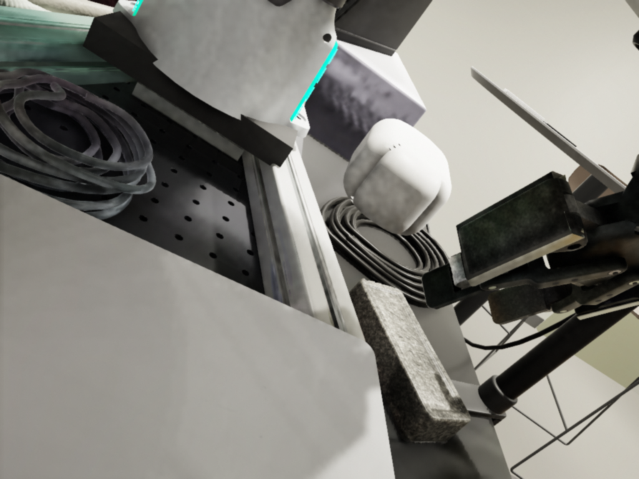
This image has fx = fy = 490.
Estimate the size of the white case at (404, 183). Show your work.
Actual size: about 11.4 cm
Endpoints: (357, 147), (439, 209)
Size in the image = sqrt((439 - 357)^2 + (209 - 147)^2) = 103 px
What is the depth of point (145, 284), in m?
0.21
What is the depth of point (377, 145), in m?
0.50
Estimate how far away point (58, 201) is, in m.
0.21
